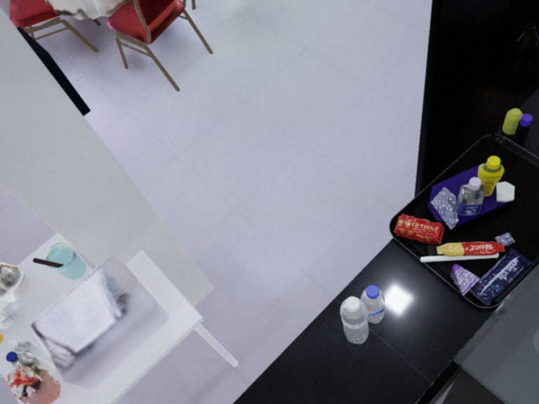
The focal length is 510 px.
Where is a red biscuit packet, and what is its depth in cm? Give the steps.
Location: (431, 236)
Opposite edges: (396, 224), (442, 235)
Span in the image = sqrt((442 - 396)^2 + (235 - 224)^2) = 47 px
Real span ≈ 12.6 cm
Depth = focal length * real span / span in the image = 510 * 12.6 / 47 = 136.7 cm
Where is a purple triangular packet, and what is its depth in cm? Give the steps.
Location: (466, 279)
Opposite edges: (452, 268), (471, 287)
Span in the image = sqrt((471 - 452)^2 + (287 - 268)^2) = 27 px
Real span ≈ 6.6 cm
Depth = focal length * real span / span in the image = 510 * 6.6 / 27 = 124.7 cm
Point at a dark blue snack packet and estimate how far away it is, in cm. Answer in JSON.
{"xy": [499, 272], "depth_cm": 131.3}
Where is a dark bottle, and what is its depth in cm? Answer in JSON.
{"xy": [525, 51], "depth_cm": 148.9}
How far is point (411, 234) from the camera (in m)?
1.393
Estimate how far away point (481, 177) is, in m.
1.339
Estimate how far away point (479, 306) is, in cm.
128.8
